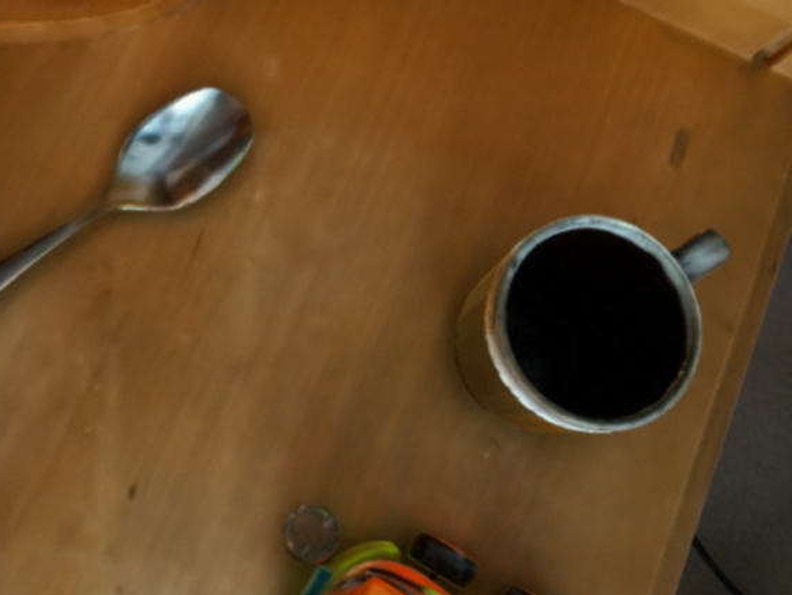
**Question:** Estimate the coin at (321, 534)'s real width, not how big it looks in the image. Measure in cm. Format: JSON
**Answer:** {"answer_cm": 2.4}

**Question:** Could you estimate how far the metal spoon at (167, 161) is from the camera, in cm? Format: JSON
**Answer:** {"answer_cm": 35.9}

**Question:** What's the minimum gripper opening that fits around the cup at (613, 315), in cm? Format: JSON
**Answer:** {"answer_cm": 8.4}

**Question:** Camera-to-coin at (321, 534) range, in cm? Format: JSON
**Answer:** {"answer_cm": 34.4}

**Question:** Now find how far the cup at (613, 315) is from the metal spoon at (167, 161). Measure in cm. Format: JSON
**Answer:** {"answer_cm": 19.8}

